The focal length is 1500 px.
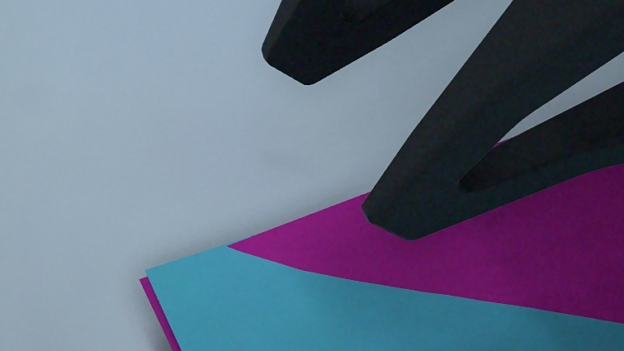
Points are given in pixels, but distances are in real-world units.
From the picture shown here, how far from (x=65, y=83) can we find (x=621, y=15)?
154mm

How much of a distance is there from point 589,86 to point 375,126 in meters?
0.046

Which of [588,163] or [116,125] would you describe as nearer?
[588,163]

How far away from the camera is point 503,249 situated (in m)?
0.287

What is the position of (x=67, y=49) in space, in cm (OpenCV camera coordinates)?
(-5.4, -2.8, 33.3)

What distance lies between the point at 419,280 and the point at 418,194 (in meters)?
0.043

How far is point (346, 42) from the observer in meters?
0.272

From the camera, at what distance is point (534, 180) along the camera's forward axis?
0.251 m

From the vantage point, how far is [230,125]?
318 millimetres

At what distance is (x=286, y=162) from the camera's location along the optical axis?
1.022 ft

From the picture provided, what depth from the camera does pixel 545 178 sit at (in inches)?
9.89

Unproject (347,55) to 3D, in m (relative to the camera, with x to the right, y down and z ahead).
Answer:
(0.006, -0.022, 0.275)

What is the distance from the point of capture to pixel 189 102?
32.2 centimetres

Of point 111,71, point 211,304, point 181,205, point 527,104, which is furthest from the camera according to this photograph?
point 111,71

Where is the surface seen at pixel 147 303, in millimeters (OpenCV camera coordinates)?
(-32, 25, 293)

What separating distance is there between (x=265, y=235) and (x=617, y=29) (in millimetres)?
98

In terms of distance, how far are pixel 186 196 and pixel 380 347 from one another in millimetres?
58

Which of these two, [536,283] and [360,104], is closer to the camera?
[536,283]

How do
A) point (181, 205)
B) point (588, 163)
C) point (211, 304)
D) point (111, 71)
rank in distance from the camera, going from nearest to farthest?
point (588, 163), point (211, 304), point (181, 205), point (111, 71)

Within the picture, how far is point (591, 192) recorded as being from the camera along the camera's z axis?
29.4 centimetres

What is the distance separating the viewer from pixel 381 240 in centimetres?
28.8

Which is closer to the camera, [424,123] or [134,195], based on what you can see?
[424,123]
